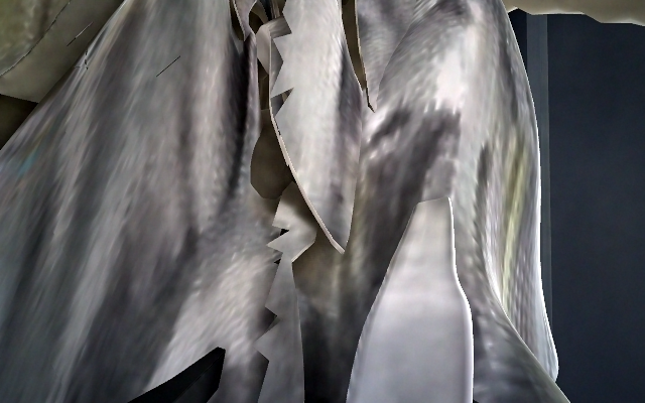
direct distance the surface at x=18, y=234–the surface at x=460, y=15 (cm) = 21.9
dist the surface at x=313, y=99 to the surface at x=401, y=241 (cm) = 6.4
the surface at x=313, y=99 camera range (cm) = 12.2
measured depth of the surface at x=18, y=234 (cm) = 14.0
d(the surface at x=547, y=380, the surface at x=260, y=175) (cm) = 12.7
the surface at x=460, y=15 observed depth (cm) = 13.9
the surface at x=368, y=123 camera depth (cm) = 13.2
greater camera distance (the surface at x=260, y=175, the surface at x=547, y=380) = surface at x=260, y=175
